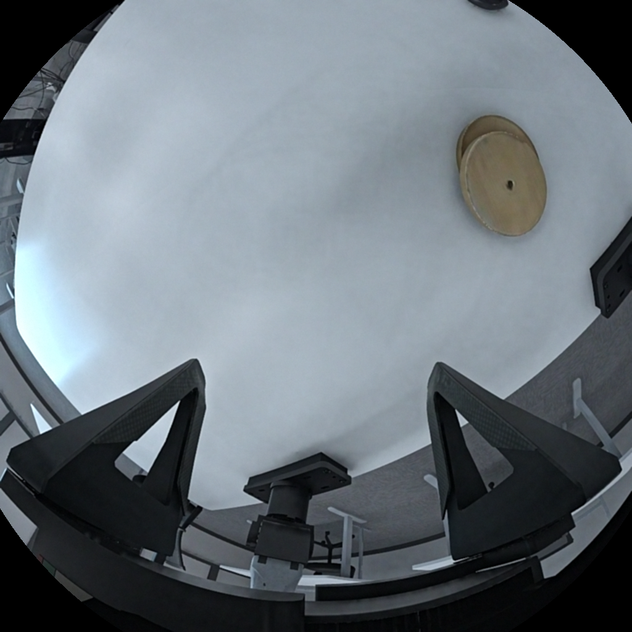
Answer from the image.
Question: Not the pixel distance, the real one: how far is the light wooden disc @ 514,178 from the spot at pixel 521,136, in m? Roughly is fine.
Answer: approximately 0.05m

Question: The light wooden disc @ 514,178 closer than 0.3m to the lens? (Y/N)
Answer: Y

Question: Compute the depth of the spot at pixel 558,357 in camera coordinates. Use m. Roughly is fine.
Answer: approximately 1.00m

